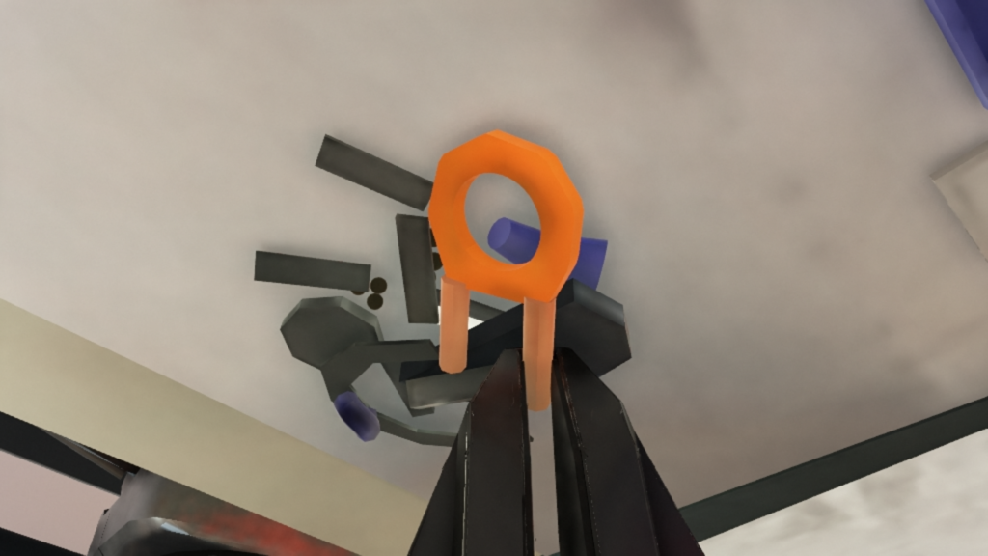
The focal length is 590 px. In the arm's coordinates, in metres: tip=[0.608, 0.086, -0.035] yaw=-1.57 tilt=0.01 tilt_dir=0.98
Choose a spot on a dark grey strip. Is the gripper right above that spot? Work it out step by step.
Dark grey strip: pixel (333, 162)
Going straight down, the gripper lands at: (535, 337)
Error right in the picture ≈ -0.035 m
Error up in the picture ≈ 0.030 m
Picture right, in the arm's axes = (cos(yaw), sin(yaw)) = (cos(-1.57), sin(-1.57)) = (0.001, -1.000)
Picture up, in the arm's axes = (-sin(yaw), cos(yaw)) = (1.000, 0.001)
Move = error right × picture right + error up × picture up = -0.035 × (0.001, -1.000) + 0.030 × (1.000, 0.001) = (0.030, 0.035) m
New position = tip + move = (0.608, 0.086) + (0.030, 0.035) = (0.638, 0.121) m
Length of the move = √(0.030² + 0.035²) = 0.046 m
Lined up (within 0.02 m)? 0.046 ≥ 0.02, so no
